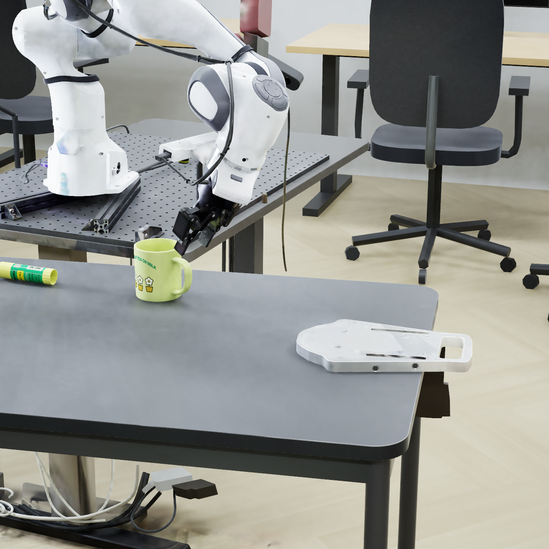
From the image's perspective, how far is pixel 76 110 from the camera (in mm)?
2651

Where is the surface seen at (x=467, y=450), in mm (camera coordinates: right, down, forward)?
(509, 465, 3381)

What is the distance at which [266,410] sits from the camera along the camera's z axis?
1872 millimetres

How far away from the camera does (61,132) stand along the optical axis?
267.7cm

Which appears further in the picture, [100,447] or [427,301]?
[427,301]

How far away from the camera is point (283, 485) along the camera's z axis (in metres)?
3.19

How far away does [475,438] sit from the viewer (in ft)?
11.31

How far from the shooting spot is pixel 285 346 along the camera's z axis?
6.922ft

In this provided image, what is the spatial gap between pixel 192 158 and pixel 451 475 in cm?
103.8

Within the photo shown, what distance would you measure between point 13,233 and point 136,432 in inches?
37.72

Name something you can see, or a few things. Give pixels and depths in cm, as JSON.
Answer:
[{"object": "glue stick", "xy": [23, 275], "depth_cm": 239.4}, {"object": "silver metal plate", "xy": [395, 345], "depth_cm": 206.8}, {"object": "yellow green mug", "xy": [158, 255], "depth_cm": 227.6}]

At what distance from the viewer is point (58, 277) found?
2.44 metres

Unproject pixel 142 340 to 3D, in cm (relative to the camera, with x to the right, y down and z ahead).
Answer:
(-22.0, 11.0, 213.0)

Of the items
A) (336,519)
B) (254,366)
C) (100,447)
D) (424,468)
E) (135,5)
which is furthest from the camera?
(424,468)

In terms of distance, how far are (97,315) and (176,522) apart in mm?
935

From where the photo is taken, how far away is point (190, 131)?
3.61m

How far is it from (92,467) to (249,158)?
3.659ft

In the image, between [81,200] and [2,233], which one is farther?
[81,200]
